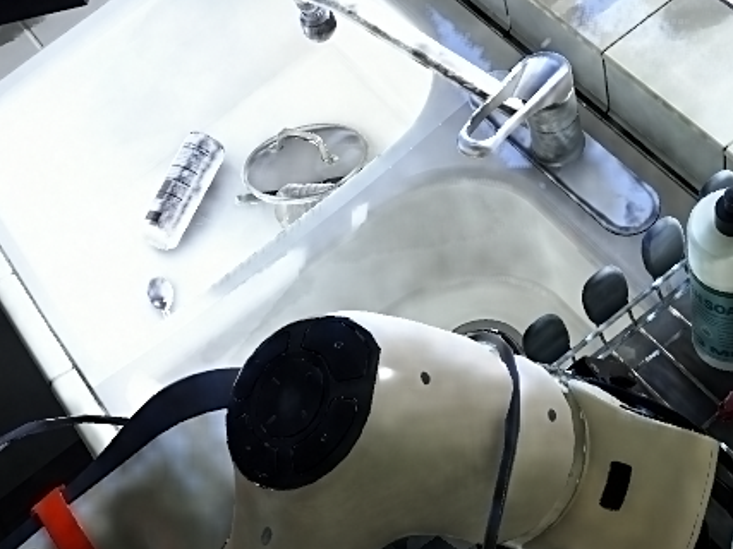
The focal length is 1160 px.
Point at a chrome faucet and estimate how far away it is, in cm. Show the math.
Pixel: (615, 199)
Edge pixels: (566, 195), (606, 151)
Apparent size = sqrt((606 - 566)^2 + (195 - 151)^2) = 59 px
True size: about 5.8 cm
Distance from the camera = focal length * true size / apparent size = 1160 * 5.8 / 59 = 114.0 cm
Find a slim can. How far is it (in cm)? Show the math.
Pixel: (170, 218)
Edge pixels: (151, 245), (211, 135)
Apparent size = sqrt((211 - 151)^2 + (245 - 135)^2) = 125 px
True size: about 16.4 cm
Distance from the camera = focal length * true size / apparent size = 1160 * 16.4 / 125 = 152.2 cm
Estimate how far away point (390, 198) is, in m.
1.17
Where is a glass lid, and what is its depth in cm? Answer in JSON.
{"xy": [275, 167], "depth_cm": 146.9}
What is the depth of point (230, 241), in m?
1.50
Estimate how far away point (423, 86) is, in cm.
137.6
